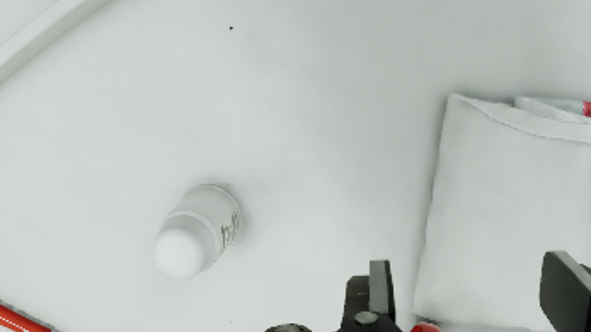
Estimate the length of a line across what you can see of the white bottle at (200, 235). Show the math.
True size ≈ 3.6 cm
Endpoints: (172, 210), (221, 255)
Size in pixels = √((221 − 172)² + (255 − 210)²) = 67 px
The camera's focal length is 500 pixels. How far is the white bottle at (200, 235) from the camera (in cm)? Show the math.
Distance from the camera = focal length × true size / size in pixels = 500 × 3.6 / 67 = 26.9 cm
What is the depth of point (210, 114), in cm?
29.7
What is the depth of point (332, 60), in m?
0.294
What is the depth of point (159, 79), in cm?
29.2
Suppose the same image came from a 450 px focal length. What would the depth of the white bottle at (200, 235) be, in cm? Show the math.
Distance from the camera = focal length × true size / size in pixels = 450 × 3.6 / 67 = 24.2 cm
